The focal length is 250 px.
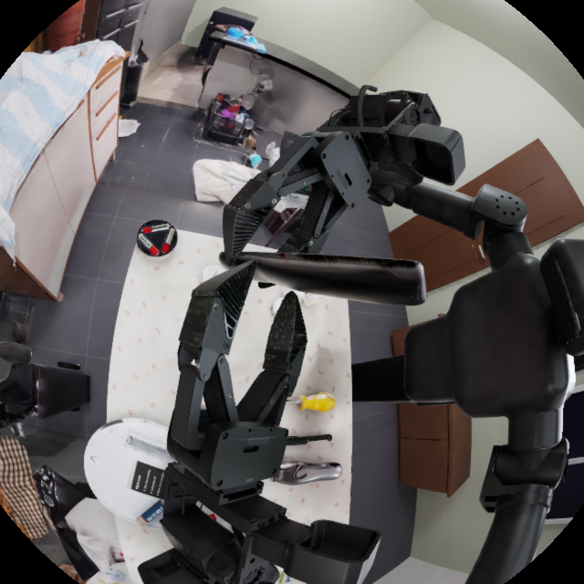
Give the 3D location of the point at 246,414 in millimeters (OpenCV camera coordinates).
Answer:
(-36, 98, 180)

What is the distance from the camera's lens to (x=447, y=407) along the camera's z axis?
1507 millimetres

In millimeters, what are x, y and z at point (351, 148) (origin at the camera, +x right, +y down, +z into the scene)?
(58, -140, 210)

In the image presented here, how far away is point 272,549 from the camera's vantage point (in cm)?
9.2

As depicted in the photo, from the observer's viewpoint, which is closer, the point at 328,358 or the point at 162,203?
the point at 328,358

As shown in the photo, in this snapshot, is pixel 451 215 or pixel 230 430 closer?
pixel 230 430

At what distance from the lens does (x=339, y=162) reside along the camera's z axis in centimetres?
21.0

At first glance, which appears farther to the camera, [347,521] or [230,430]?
[347,521]

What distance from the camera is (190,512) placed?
0.15 m

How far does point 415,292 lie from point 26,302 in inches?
70.25

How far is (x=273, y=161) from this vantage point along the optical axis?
1.11m

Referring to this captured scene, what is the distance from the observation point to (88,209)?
1.21m

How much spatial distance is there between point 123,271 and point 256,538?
1.55m

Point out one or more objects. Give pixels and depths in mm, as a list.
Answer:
- grey hair clipper [291,473]: 298 mm
- round puck light [156,238]: 334 mm
- yellow screwdriver [312,402]: 365 mm
- black upright appliance [32,392]: 433 mm

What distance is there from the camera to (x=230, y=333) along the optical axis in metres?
0.16

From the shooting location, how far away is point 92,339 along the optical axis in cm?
105.2

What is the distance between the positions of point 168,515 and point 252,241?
1753 mm

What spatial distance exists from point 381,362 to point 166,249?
0.73 meters
